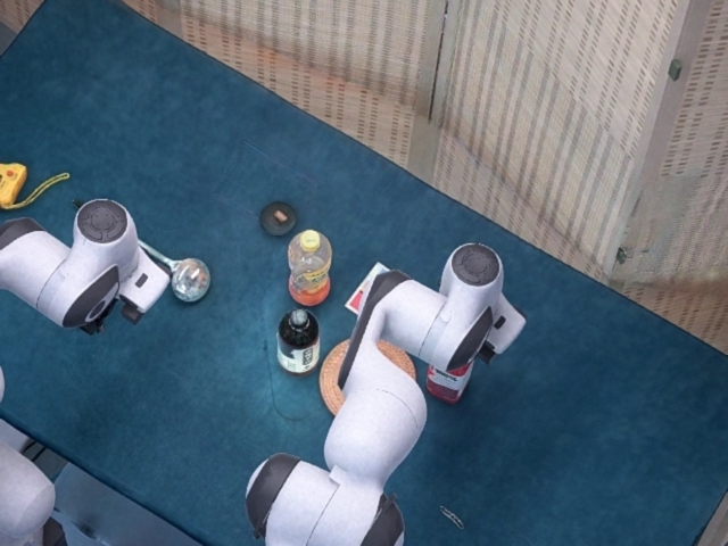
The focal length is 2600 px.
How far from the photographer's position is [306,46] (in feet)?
14.743

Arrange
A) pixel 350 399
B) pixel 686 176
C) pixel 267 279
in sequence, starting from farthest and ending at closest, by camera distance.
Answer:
pixel 267 279
pixel 686 176
pixel 350 399

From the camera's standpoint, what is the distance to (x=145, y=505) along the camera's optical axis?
407.7 centimetres

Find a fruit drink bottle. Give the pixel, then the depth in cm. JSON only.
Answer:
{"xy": [303, 275], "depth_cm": 406.8}

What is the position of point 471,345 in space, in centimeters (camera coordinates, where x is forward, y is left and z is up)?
(366.7, -15.2, -10.2)

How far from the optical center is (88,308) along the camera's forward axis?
11.670ft

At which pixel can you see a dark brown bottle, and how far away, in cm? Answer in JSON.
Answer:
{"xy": [297, 344], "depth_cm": 401.6}

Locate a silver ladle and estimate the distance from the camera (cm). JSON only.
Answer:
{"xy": [195, 282], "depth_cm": 417.3}

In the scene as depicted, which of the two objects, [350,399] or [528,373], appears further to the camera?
[528,373]

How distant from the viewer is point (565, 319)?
420.5 cm

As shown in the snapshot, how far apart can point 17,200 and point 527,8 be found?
0.914m

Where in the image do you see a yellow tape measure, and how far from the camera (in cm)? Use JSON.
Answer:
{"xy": [9, 185], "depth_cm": 422.0}

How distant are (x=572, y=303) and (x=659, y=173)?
0.389 metres

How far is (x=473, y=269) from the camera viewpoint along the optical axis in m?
3.658

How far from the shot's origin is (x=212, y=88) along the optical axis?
4332 millimetres

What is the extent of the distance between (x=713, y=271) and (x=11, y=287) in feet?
4.320

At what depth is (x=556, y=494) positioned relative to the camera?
409.9cm

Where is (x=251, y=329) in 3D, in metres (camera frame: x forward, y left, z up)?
(4.182, 0.181, -0.091)

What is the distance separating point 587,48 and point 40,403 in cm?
104.5

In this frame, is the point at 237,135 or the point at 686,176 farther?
the point at 237,135

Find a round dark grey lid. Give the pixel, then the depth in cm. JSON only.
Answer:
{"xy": [282, 221], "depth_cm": 422.4}

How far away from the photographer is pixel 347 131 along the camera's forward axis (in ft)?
15.702
